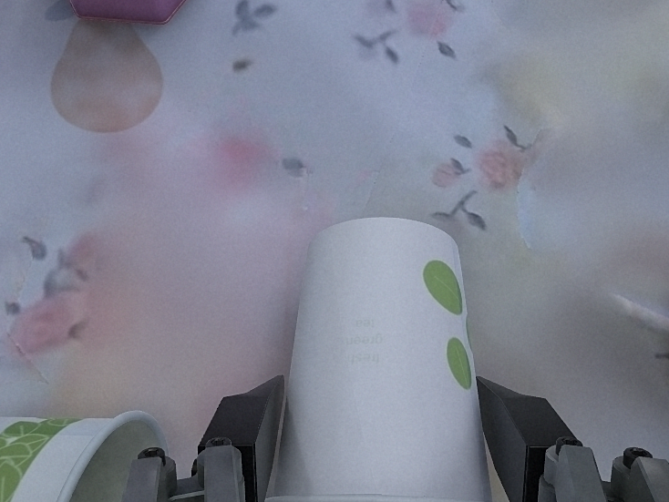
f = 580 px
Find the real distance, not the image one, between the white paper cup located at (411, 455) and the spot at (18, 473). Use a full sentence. The straight-line distance between the white paper cup located at (411, 455) and the spot at (18, 473) is 100 millimetres.
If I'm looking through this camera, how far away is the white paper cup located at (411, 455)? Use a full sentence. From the viewpoint of this photo, the white paper cup located at (411, 455) is 137 millimetres away.
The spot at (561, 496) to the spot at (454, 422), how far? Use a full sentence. distance from the spot at (561, 496) to the spot at (454, 422) is roughly 43 millimetres
